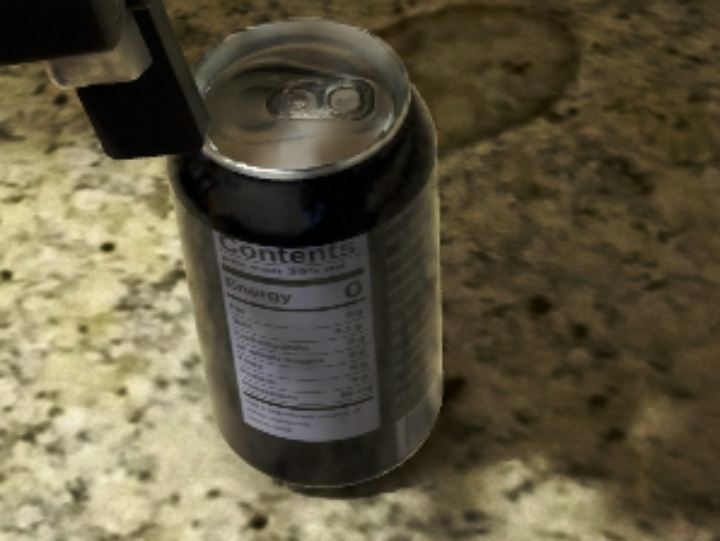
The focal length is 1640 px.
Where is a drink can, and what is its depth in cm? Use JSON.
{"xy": [276, 223], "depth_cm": 37.2}
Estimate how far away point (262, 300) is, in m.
0.391
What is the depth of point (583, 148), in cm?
53.3
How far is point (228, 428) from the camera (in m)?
0.446
